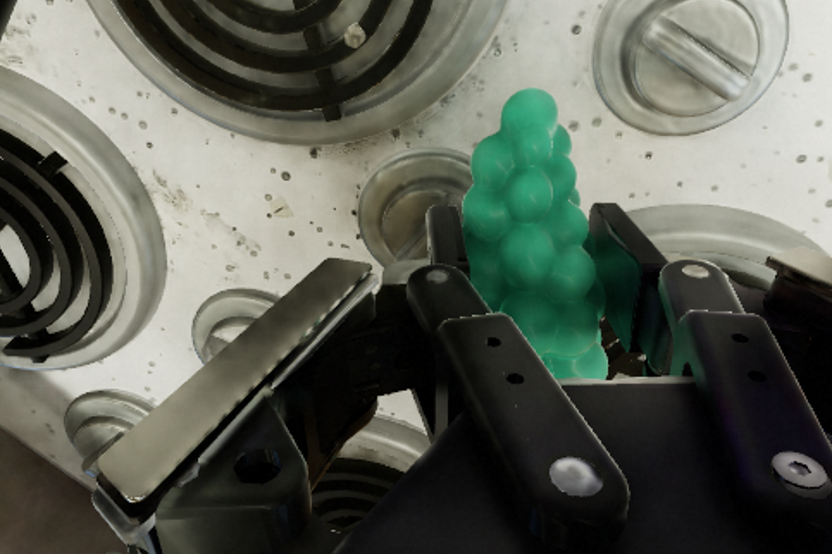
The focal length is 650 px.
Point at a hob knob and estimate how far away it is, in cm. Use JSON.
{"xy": [703, 55], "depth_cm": 17.2}
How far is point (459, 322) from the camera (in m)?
0.102
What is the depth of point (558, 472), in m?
0.073
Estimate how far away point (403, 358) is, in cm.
12.4
